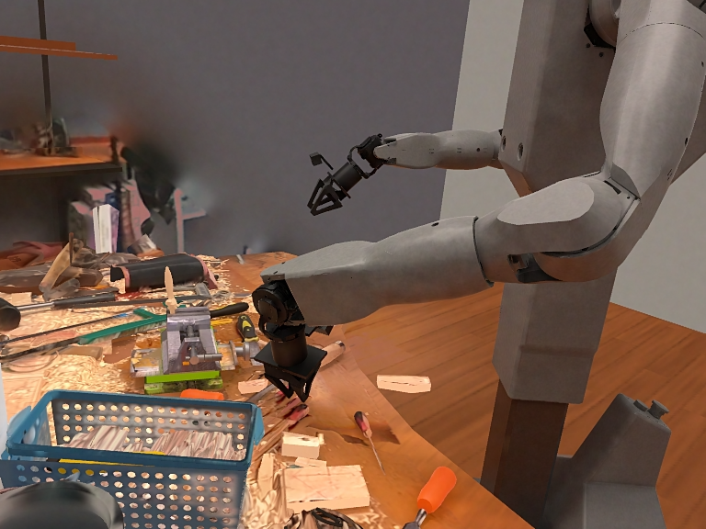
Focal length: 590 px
[INFO] the bench vise near <185, 366> depth estimate (millimetres): 959
[INFO] the wooden plank near <346, 488>/the black rubber mallet near <10, 319> farther from lens: black rubber mallet
[INFO] closer to camera (the blue plastic basket near <31, 451> vs the spot at pixel <387, 385>): blue plastic basket near <31, 451>
[INFO] the spot at pixel <550, 188> or the spot at pixel <139, 317> nearer camera: spot at pixel <550, 188>
[INFO] depth reading for the spot at pixel <470, 287> (millimetres): 745
[INFO] spatial distance the wooden plank near <346, 488> to the bench vise near <185, 366> (millimetres): 335
